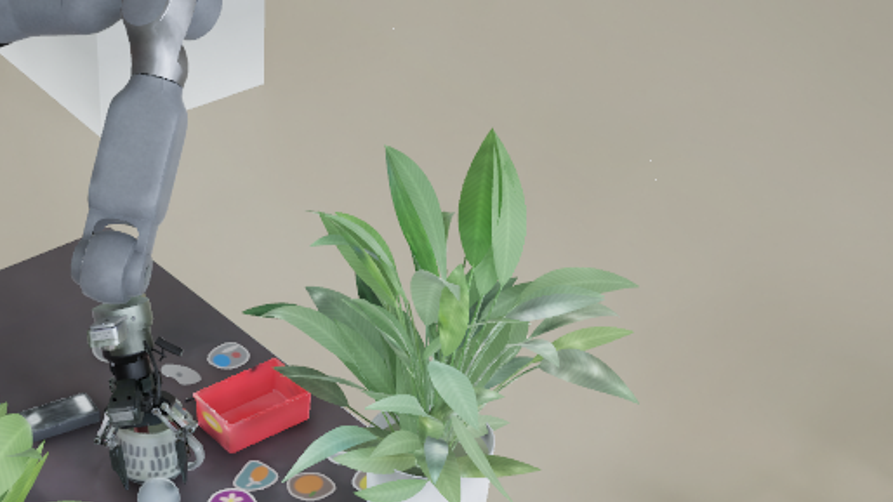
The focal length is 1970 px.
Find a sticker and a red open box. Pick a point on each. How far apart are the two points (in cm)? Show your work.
Sticker: at (244, 499), depth ≈ 264.9 cm
Red open box: at (273, 402), depth ≈ 281.6 cm
Difference across the image ≈ 13.6 cm
Depth difference = 281.6 - 264.9 = 16.7 cm
Straight-line distance = sqrt(difference across the image^2 + depth difference^2) = sqrt(13.6^2 + 16.7^2) = 21.5 cm
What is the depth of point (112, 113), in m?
2.51
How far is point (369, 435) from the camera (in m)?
2.44
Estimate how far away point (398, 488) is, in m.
2.42
